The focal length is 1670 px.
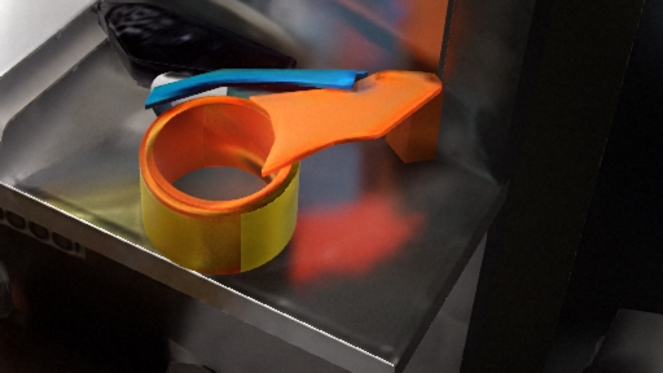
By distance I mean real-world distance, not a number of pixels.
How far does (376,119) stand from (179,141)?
0.114 meters

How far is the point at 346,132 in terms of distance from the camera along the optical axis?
0.922m

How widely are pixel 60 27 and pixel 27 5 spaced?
0.099 feet

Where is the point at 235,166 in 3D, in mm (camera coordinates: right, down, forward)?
(-57, -12, 979)

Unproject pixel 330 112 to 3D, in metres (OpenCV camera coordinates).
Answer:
(0.000, -0.042, 0.932)

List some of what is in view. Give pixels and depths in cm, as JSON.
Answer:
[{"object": "yellow orange tape dispenser", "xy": [206, 236], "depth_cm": 90.4}]

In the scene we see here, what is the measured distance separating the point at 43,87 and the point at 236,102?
121mm

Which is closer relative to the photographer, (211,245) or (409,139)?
(211,245)

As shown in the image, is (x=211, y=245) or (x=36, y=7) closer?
(x=211, y=245)

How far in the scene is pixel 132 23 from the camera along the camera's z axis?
1.016m

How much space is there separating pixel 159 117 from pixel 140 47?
3.41 inches

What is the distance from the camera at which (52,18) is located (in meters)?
0.995

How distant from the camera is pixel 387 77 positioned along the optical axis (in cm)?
95.0

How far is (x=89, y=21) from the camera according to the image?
3.406ft

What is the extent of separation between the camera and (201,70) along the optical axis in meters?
0.997

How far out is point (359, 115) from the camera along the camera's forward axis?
36.63 inches

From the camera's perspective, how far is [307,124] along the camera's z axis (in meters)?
0.925
